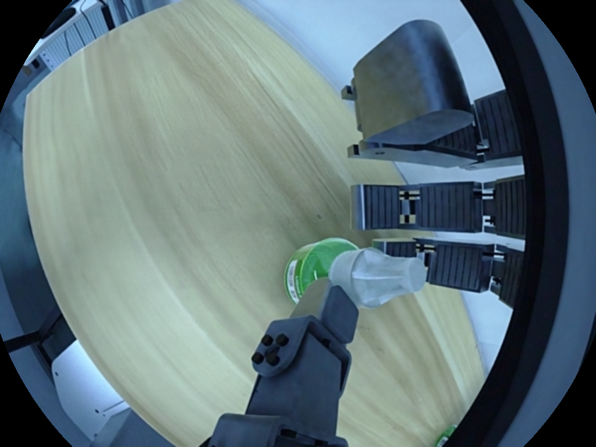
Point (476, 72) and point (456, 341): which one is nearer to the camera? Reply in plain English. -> Point (476, 72) is in front.
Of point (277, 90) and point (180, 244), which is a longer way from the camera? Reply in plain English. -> Point (277, 90) lies farther out.
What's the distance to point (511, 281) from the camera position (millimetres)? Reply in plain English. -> Depth: 56mm.
